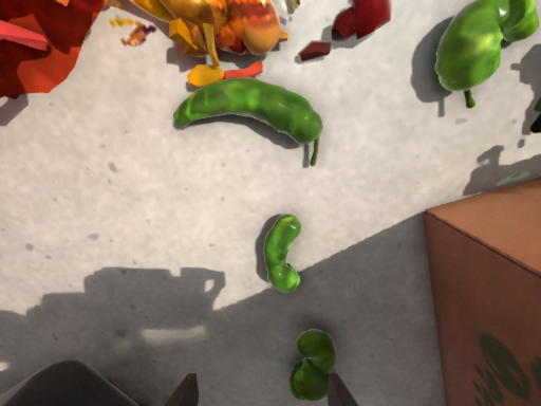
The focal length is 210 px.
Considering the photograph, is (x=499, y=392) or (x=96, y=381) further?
(x=96, y=381)

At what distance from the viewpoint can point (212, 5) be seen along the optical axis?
0.403ft

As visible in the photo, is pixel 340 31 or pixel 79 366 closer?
pixel 340 31

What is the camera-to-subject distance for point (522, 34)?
0.139 m

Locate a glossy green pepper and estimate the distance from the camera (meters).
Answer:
(472,32), 0.126 meters

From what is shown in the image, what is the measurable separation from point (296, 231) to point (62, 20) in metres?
0.220

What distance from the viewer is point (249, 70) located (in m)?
0.151

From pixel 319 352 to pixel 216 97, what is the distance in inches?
9.01

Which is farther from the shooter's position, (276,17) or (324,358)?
(324,358)

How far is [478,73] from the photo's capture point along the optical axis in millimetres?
132

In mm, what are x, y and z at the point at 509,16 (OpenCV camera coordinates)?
(139, -108, 124)

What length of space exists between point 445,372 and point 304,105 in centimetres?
31.7

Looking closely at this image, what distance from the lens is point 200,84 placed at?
0.152m

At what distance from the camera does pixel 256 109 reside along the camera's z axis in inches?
5.62

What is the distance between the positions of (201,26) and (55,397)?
0.938 feet

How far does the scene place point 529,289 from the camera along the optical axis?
0.361 ft

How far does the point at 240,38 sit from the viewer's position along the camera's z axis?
13.7cm

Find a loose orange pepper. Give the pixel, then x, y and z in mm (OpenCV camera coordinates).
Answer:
(241,26), at (-18, -108, 130)

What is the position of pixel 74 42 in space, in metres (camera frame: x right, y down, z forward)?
(-0.140, -0.114, 0.152)
